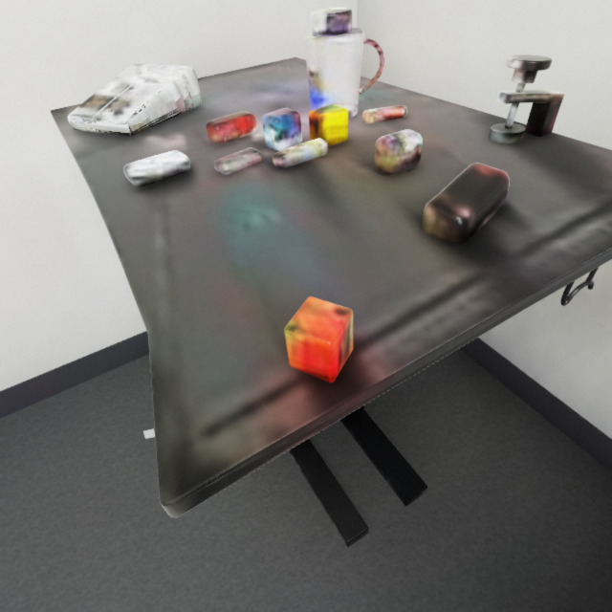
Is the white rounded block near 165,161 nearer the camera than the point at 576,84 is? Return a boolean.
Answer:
True
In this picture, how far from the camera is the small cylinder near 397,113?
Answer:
70.5 cm, roughly.
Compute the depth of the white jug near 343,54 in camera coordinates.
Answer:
The camera is 65.5 cm from the white jug near 343,54.
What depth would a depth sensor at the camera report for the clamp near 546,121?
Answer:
Looks like 59.8 cm.
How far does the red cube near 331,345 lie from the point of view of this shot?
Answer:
It's about 28.0 cm away.
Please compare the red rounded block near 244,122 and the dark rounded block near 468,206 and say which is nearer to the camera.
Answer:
Looks like the dark rounded block.
